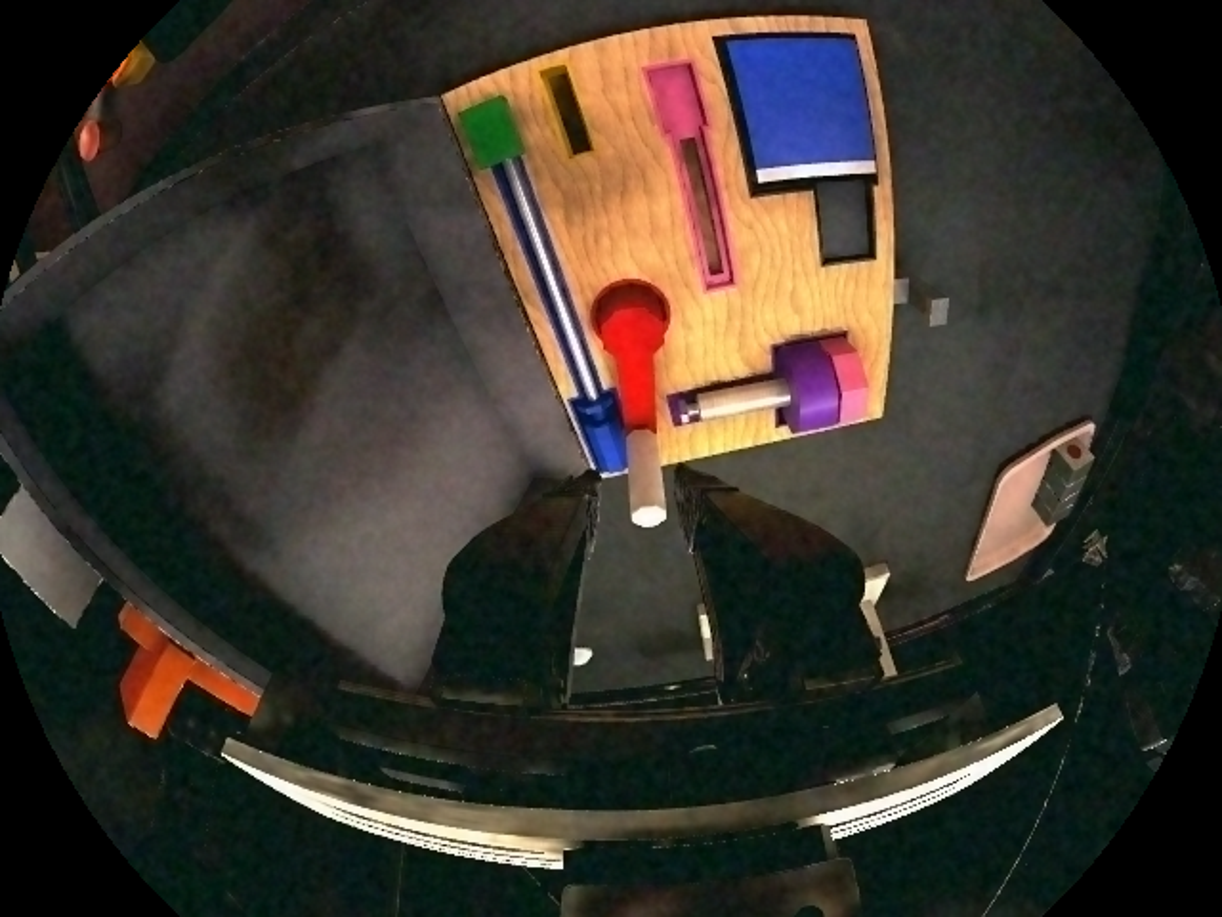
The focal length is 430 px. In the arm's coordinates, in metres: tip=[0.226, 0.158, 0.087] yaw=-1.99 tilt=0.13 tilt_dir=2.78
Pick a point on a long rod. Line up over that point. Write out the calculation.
Long rod: at (604, 417)
Going straight down, the gripper lands at: (629, 383)
Error right in the picture ≈ -0.012 m
Error up in the picture ≈ -0.027 m
Picture right, in the arm's axes = (cos(yaw), sin(yaw)) = (cos(-1.99), sin(-1.99)) = (-0.407, -0.913)
Picture up, in the arm's axes = (-sin(yaw), cos(yaw)) = (0.913, -0.407)
Move = error right × picture right + error up × picture up = -0.012 × (-0.407, -0.913) + (-0.027) × (0.913, -0.407) = (-0.020, 0.022) m
New position = tip + move = (0.226, 0.158) + (-0.020, 0.022) = (0.206, 0.180) m
Distance to move = √((-0.020)² + 0.022²) = 0.030 m
Lined up before moving (within 0.02 m)? 0.030 ≥ 0.02, so no
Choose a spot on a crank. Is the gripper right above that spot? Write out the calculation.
Crank: at (629, 337)
Going straight down, the gripper lands at: (629, 383)
Error right in the picture ≈ 0.000 m
Error up in the picture ≈ 0.025 m
Picture right, in the arm's axes = (cos(yaw), sin(yaw)) = (cos(-1.99), sin(-1.99)) = (-0.407, -0.913)
Picture up, in the arm's axes = (-sin(yaw), cos(yaw)) = (0.913, -0.407)
Move = error right × picture right + error up × picture up = 0.000 × (-0.407, -0.913) + 0.025 × (0.913, -0.407) = (0.023, -0.010) m
New position = tip + move = (0.226, 0.158) + (0.023, -0.010) = (0.249, 0.148) m
Distance to move = √(0.023² + (-0.010)²) = 0.025 m
Lined up (within 0.02 m)? 0.025 ≥ 0.02, so no
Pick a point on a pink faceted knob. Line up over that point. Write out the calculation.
Pink faceted knob: at (854, 409)
Going straight down, the gripper lands at: (629, 383)
Error right in the picture ≈ 0.107 m
Error up in the picture ≈ -0.003 m
Picture right, in the arm's axes = (cos(yaw), sin(yaw)) = (cos(-1.99), sin(-1.99)) = (-0.407, -0.913)
Picture up, in the arm's axes = (-sin(yaw), cos(yaw)) = (0.913, -0.407)
Move = error right × picture right + error up × picture up = 0.107 × (-0.407, -0.913) + (-0.003) × (0.913, -0.407) = (-0.046, -0.096) m
New position = tip + move = (0.226, 0.158) + (-0.046, -0.096) = (0.180, 0.062) m
Distance to move = √((-0.046)² + (-0.096)²) = 0.106 m
Lined up before moving (within 0.02 m)? 0.106 ≥ 0.02, so no
